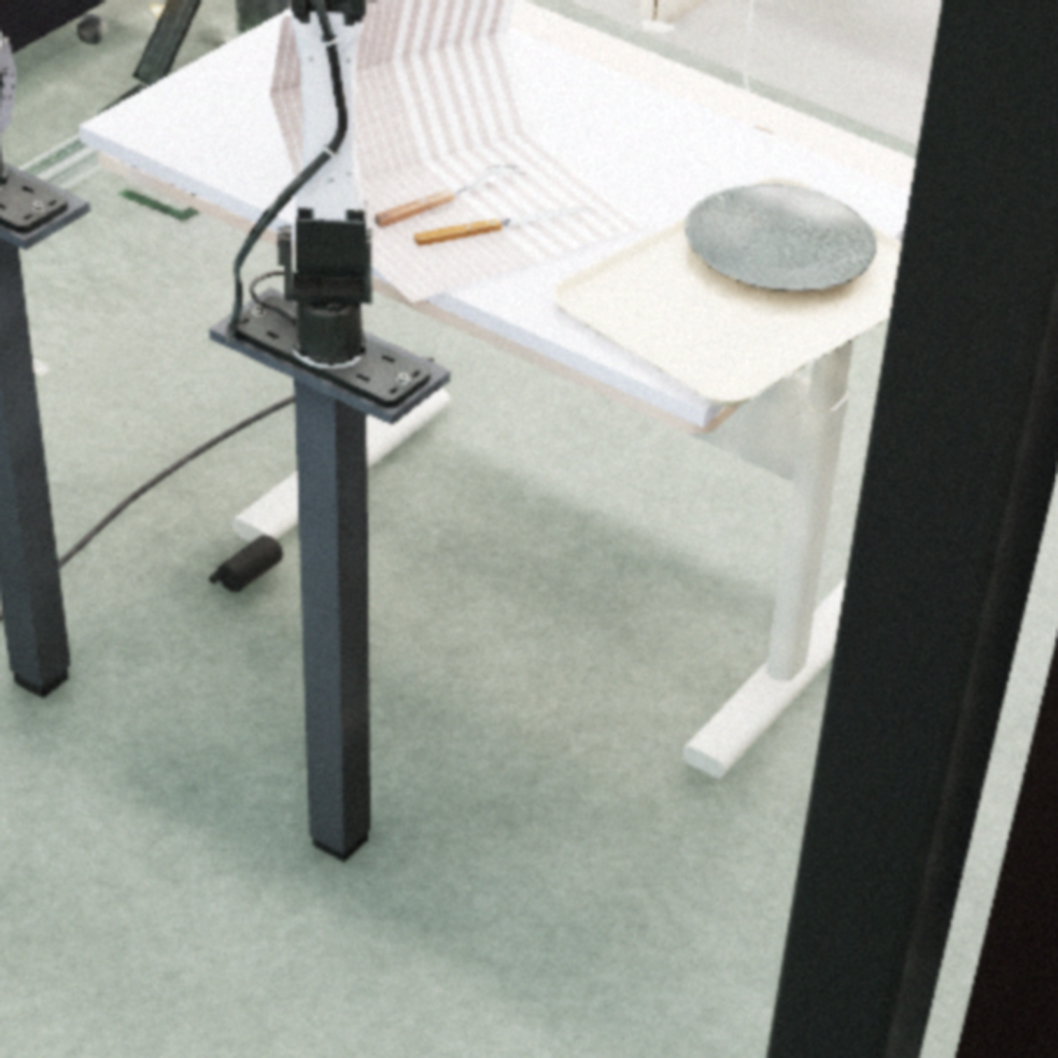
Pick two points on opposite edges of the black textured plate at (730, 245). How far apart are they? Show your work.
Actual size ≈ 20.9 cm
Edge pixels: (685, 237), (876, 237)
Size in the image = 876 - 685 = 191 px
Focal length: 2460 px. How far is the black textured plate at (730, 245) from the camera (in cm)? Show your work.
Distance = focal length * actual size / size in the image = 2460 * 20.9 / 191 = 269.2 cm
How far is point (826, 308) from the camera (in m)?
2.614
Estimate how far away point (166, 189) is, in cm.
267.9
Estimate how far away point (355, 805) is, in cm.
285.0
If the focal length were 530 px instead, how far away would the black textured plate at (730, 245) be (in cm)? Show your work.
Distance = focal length * actual size / size in the image = 530 * 20.9 / 191 = 58.0 cm
